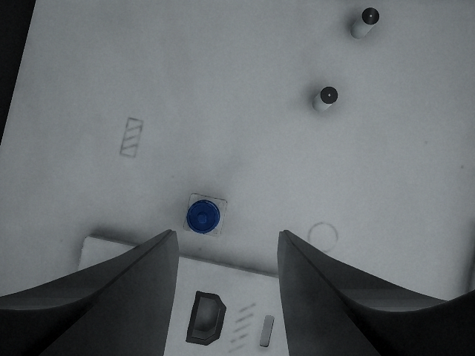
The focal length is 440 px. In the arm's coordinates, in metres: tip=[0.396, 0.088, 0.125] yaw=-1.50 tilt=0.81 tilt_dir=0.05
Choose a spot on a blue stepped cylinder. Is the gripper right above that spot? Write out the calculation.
Blue stepped cylinder: pixel (205, 213)
Going straight down, the gripper lands at: (227, 222)
Error right in the picture ≈ -0.010 m
Error up in the picture ≈ 0.005 m
Picture right, in the arm's axes = (cos(yaw), sin(yaw)) = (cos(-1.50), sin(-1.50)) = (0.071, -0.997)
Picture up, in the arm's axes = (-sin(yaw), cos(yaw)) = (0.997, 0.071)
Move = error right × picture right + error up × picture up = -0.010 × (0.071, -0.997) + 0.005 × (0.997, 0.071) = (0.004, 0.010) m
New position = tip + move = (0.396, 0.088) + (0.004, 0.010) = (0.400, 0.098) m
Distance to move = √(0.004² + 0.010²) = 0.011 m
Lined up (within 0.02 m)? 0.011 < 0.02, so yes
